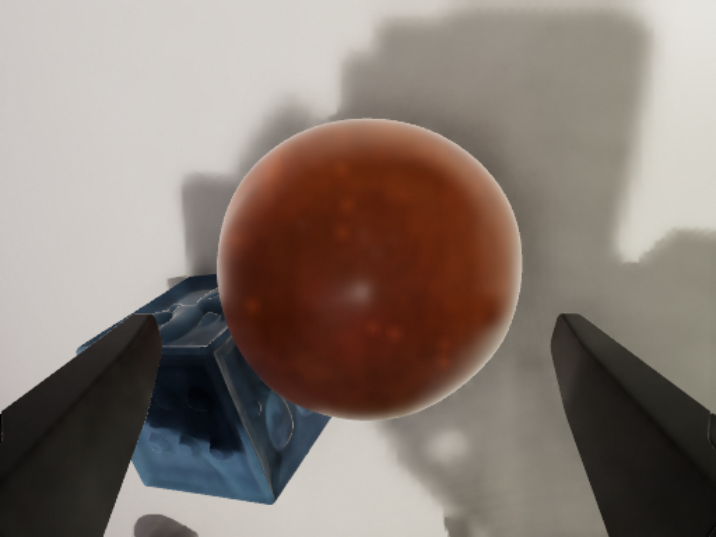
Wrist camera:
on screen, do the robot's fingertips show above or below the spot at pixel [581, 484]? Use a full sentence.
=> In the picture, the robot's fingertips are above the spot at pixel [581, 484].
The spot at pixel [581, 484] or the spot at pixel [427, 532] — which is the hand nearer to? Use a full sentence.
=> Considering the spot at pixel [581, 484] and the spot at pixel [427, 532], the one nearest the gripper tips turns out to be the spot at pixel [581, 484].
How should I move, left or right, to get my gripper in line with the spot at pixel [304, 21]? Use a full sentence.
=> To center on the spot at pixel [304, 21], the arm must translate left.
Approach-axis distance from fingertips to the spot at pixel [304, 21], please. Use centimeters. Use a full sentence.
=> Along the tool axis, the spot at pixel [304, 21] sits beyond the tool tip by 7.2 cm.
